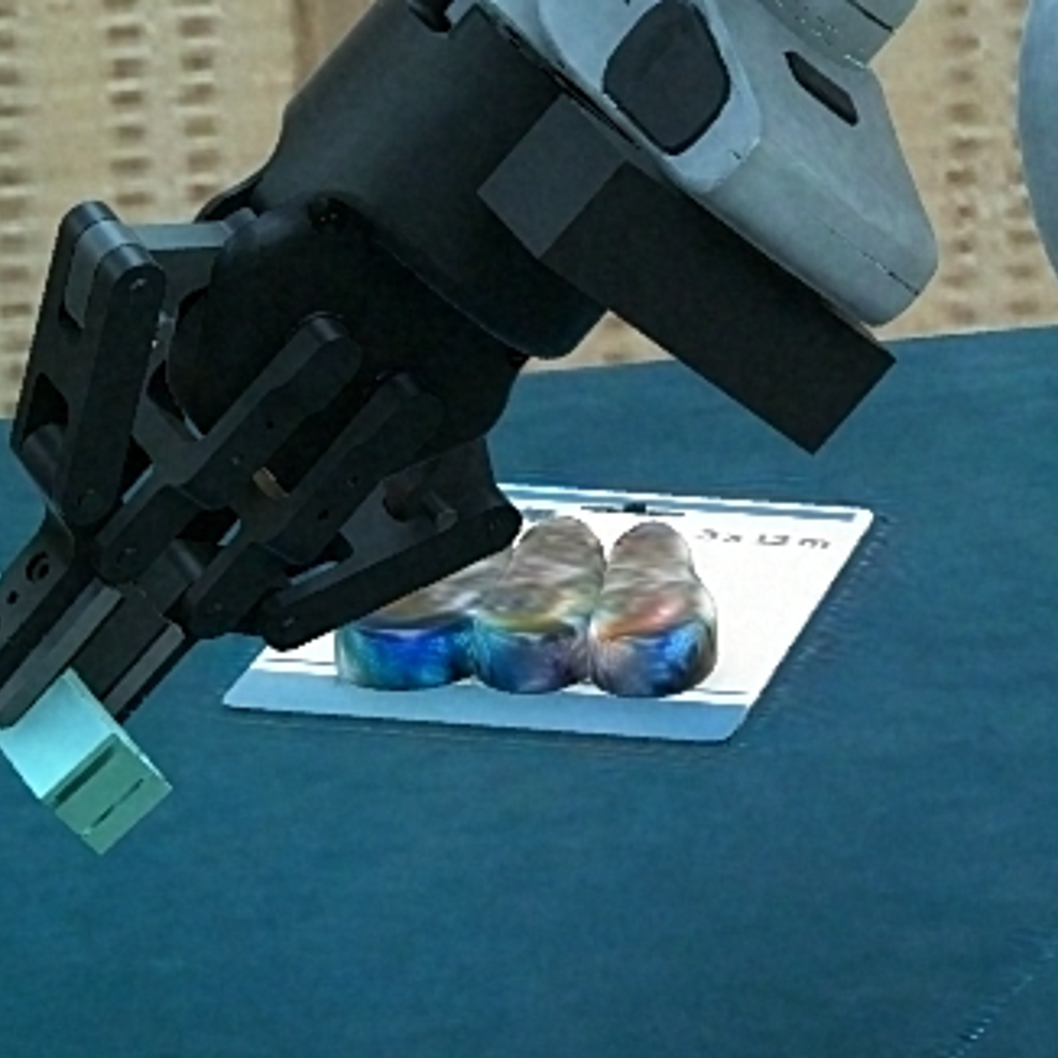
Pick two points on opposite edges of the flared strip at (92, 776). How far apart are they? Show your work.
Real span: about 3.1 cm
Edge pixels: (32, 706), (132, 824)
Span in pixels = sqrt((132 - 32)^2 + (824 - 706)^2) = 155 px
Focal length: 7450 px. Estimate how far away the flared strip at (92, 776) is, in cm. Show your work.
Distance = focal length * real span / span in pixels = 7450 * 3.1 / 155 = 149.0 cm
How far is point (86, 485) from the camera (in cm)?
145.5
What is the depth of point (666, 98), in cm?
140.5
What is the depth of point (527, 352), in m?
1.463
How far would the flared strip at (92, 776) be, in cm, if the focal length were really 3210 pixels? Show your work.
Distance = focal length * real span / span in pixels = 3210 * 3.1 / 155 = 64.2 cm
